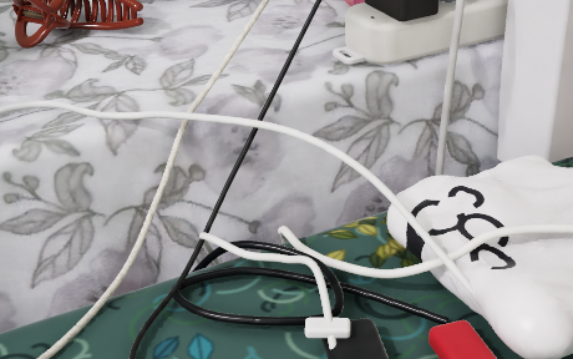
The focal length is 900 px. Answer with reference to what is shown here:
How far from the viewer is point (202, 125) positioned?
54.7 cm

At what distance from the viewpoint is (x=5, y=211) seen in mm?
514

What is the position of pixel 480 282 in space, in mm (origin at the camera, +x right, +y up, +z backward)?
(96, -51, -445)

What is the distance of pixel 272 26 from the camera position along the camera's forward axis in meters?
0.66

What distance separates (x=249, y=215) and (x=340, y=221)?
0.233 feet

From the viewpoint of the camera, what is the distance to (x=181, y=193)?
560mm

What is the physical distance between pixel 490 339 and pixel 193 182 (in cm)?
21.0

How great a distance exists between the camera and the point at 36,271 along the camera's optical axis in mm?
538

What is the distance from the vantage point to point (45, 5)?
62.4 centimetres

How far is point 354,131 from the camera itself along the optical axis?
59.1 centimetres

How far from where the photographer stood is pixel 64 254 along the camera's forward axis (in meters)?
0.54

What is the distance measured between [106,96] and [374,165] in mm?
183

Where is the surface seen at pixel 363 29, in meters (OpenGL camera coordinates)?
(0.049, 0.097, -0.582)

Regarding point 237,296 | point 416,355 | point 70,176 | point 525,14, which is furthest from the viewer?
point 525,14

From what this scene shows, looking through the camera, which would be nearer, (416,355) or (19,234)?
(416,355)

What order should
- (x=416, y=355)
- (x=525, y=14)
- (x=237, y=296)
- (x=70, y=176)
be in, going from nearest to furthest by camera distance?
(x=416, y=355) → (x=237, y=296) → (x=70, y=176) → (x=525, y=14)

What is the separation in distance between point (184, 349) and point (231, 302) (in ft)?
0.14

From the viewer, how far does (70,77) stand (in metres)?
0.59

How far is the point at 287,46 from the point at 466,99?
12.8 cm

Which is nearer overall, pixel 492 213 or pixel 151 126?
pixel 492 213

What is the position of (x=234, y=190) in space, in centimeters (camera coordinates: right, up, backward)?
(-3.3, -0.7, -57.2)

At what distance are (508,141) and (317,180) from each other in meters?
0.14

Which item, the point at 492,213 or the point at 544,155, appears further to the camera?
the point at 544,155
